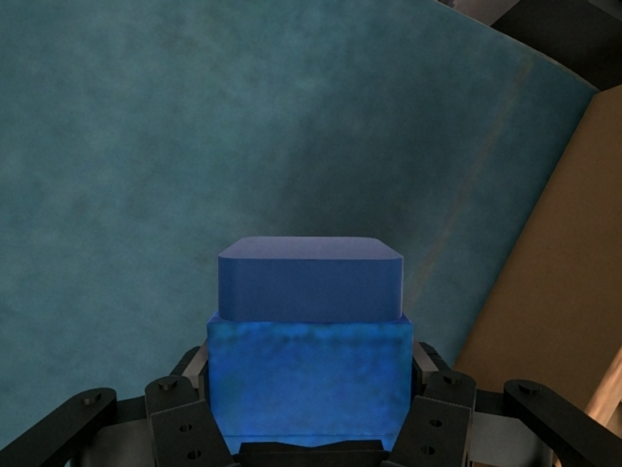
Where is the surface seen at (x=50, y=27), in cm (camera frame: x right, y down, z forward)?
(-16.6, -13.1, 23.9)

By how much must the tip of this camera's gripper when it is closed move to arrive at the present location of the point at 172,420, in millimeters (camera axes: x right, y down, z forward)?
(-29, -9, -69)

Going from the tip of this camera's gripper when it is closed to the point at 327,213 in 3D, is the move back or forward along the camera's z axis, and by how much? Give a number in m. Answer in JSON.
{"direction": "forward", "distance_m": 0.108}

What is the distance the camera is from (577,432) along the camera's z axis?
0.08m

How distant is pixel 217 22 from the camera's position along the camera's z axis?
0.24 m

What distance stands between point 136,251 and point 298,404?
0.19m

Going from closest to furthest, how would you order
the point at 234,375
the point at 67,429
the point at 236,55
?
the point at 67,429 → the point at 234,375 → the point at 236,55

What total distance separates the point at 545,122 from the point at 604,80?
0.12 metres

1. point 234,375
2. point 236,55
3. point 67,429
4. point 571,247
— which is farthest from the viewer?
point 236,55

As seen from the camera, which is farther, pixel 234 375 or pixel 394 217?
pixel 394 217

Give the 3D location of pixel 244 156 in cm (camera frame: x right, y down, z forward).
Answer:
(-4.5, -5.2, 25.1)

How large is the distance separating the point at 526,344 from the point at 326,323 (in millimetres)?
150

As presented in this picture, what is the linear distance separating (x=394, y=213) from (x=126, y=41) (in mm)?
208

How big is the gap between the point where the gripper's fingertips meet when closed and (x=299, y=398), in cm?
3.1

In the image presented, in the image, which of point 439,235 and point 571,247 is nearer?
point 571,247

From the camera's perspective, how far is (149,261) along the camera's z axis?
0.26 metres

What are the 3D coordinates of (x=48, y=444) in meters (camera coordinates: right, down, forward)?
(-0.056, 0.045, 0.080)

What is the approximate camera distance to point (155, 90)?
0.24m

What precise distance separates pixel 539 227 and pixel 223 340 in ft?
0.72

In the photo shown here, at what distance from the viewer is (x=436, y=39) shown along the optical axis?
0.800 ft

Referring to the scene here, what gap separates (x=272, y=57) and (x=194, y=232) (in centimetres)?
12.7

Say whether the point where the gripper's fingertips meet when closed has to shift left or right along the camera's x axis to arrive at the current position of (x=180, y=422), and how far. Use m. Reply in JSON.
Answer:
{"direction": "left", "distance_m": 0.027}

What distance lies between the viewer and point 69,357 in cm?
26.6

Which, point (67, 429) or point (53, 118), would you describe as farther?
point (53, 118)

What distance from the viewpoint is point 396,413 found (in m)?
0.12

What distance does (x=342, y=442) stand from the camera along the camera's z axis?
0.08 m

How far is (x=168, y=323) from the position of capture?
0.867ft
